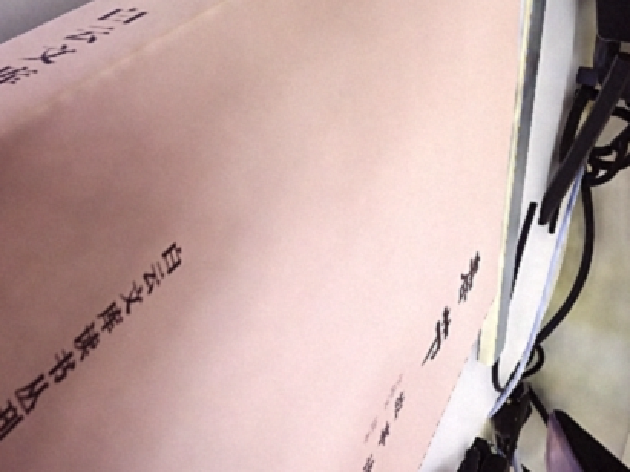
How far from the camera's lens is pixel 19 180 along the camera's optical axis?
0.212 feet

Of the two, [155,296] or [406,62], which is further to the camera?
[406,62]

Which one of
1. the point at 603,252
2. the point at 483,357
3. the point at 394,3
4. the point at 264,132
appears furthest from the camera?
the point at 603,252

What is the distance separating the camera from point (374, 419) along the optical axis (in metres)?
0.17

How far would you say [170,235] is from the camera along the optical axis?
85 mm

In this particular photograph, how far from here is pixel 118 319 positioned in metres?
0.08

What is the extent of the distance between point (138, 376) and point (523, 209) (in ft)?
0.97

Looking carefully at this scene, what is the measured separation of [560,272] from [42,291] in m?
0.47

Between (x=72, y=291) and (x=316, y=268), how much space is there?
57mm

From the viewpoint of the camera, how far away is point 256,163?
99 millimetres

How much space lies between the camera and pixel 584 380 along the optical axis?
532mm

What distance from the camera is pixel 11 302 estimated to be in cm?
6.6

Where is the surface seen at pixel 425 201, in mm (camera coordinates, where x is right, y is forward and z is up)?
(27, 172, 8)

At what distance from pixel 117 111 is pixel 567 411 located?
1.834ft

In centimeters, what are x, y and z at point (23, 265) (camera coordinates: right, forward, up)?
(-2.7, 6.7, -0.3)

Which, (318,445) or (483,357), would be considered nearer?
(318,445)

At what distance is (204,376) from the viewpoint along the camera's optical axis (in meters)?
0.10

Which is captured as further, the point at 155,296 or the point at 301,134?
the point at 301,134

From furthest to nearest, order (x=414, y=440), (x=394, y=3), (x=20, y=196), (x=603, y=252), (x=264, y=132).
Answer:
(x=603, y=252) > (x=414, y=440) > (x=394, y=3) > (x=264, y=132) > (x=20, y=196)

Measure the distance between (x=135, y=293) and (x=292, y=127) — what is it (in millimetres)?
38

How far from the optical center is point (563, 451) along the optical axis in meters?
0.10

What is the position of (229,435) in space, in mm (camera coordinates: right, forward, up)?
(-13, 107, -31)

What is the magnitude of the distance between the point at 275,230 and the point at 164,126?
31mm
